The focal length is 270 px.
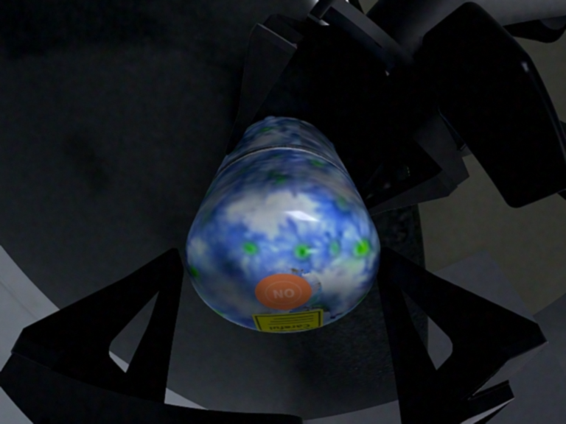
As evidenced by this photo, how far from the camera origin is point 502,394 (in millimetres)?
46

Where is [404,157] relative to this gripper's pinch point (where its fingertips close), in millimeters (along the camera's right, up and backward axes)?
(76, 54, -38)

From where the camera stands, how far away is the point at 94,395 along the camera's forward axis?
34 mm

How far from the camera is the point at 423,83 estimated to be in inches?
3.87

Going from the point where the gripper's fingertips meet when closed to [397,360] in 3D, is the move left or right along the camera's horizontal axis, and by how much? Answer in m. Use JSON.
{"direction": "right", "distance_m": 0.047}

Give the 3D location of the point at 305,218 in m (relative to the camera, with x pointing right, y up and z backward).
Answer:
(0.007, -0.002, -0.090)

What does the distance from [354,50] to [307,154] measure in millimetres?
76

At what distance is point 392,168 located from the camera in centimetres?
17.6

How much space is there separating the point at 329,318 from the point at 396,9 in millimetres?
148

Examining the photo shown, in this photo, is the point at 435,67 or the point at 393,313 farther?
the point at 393,313

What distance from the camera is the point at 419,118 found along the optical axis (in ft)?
0.36

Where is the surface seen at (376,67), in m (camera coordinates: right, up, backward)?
(0.054, 0.084, -0.136)

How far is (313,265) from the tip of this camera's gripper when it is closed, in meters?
0.02

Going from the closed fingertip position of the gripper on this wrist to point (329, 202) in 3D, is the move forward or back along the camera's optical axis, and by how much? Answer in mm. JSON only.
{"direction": "back", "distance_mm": 24}

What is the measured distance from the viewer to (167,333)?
95 millimetres

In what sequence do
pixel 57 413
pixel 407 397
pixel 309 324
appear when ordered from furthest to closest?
pixel 309 324, pixel 407 397, pixel 57 413

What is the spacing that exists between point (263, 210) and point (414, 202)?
98mm

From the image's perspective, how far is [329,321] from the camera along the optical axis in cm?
12.2

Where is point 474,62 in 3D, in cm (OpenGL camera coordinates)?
(3.6, 2.8, -3.6)

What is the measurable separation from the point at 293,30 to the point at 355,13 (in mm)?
33

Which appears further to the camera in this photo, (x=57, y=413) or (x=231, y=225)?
(x=231, y=225)

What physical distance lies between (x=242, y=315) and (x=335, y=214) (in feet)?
0.21

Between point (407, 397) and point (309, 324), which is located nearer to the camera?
point (407, 397)

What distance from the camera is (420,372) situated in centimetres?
8.3

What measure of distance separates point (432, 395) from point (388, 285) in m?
0.05

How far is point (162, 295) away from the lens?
0.333 feet

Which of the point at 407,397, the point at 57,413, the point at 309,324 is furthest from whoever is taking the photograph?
the point at 309,324
